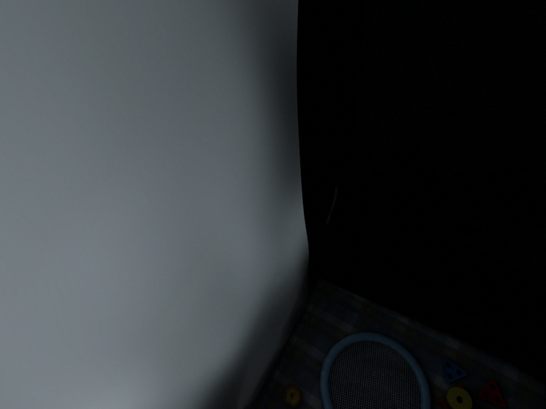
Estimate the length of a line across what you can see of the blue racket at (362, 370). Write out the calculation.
Real size: about 22.0 cm
Edges: (321, 370), (422, 370)
Size in the image = 422 - 321 = 101 px
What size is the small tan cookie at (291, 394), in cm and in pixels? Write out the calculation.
Real size: about 4.5 cm
Edges: (283, 391), (301, 399)
Size in the image = sqrt((301 - 283)^2 + (399 - 391)^2) = 20 px
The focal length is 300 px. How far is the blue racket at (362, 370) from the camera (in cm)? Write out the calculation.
Depth = focal length * real size / size in the image = 300 * 22.0 / 101 = 65.3 cm
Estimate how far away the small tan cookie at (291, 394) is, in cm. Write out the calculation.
Depth = focal length * real size / size in the image = 300 * 4.5 / 20 = 67.5 cm
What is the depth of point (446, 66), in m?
0.64
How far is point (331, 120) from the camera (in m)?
0.92
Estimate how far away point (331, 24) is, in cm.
68.6
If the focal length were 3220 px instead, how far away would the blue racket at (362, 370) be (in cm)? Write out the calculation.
Depth = focal length * real size / size in the image = 3220 * 22.0 / 101 = 701.4 cm
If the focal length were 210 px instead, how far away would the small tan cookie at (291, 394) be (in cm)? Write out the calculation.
Depth = focal length * real size / size in the image = 210 * 4.5 / 20 = 47.2 cm
